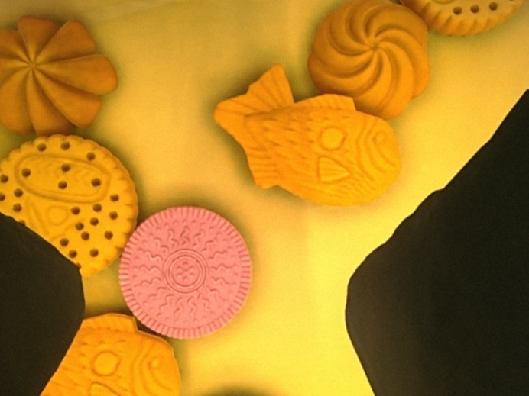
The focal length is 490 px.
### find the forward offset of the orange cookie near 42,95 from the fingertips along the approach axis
7.5 cm

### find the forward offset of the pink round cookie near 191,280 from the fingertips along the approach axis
5.6 cm

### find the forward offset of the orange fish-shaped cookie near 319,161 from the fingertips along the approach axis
6.6 cm

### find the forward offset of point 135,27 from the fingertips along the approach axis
9.9 cm

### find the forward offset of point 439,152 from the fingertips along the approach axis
8.5 cm

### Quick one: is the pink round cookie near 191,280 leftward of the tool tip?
yes

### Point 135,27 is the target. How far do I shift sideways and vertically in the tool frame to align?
left 3.3 cm, then up 4.3 cm

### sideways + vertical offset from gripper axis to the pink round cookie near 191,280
left 1.2 cm, then down 3.6 cm

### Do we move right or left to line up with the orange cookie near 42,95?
left

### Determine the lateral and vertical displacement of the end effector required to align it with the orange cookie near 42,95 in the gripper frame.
left 6.0 cm, then up 2.2 cm

